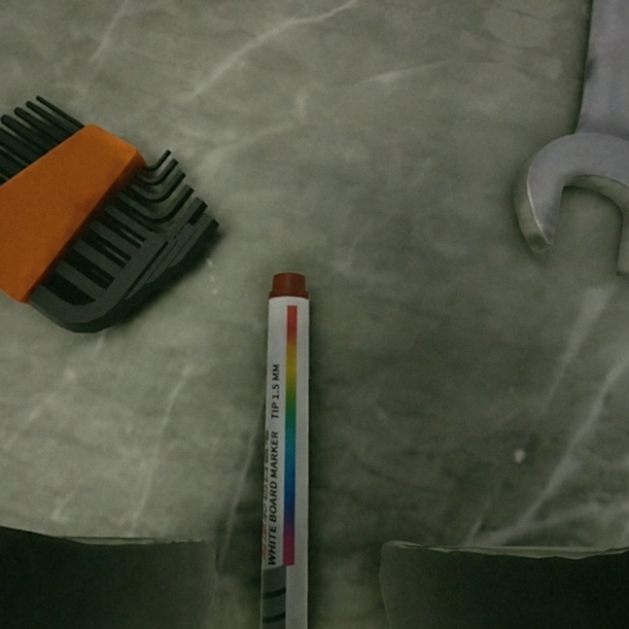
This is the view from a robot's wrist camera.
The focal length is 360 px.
For point x=281, y=508 and point x=394, y=12, which is farther from the camera?
Farther: point x=394, y=12
What's the distance from my viewpoint to point x=306, y=476?
85 millimeters from the camera.
please estimate depth for the white whiteboard marker near x=286, y=375
Approximately 85 millimeters.
Is point x=445, y=313 nearer the camera than point x=293, y=559 is? Answer yes or no.
No
what is distance of point x=273, y=72 to the camera
Point x=273, y=72 sits about 110 millimeters away.
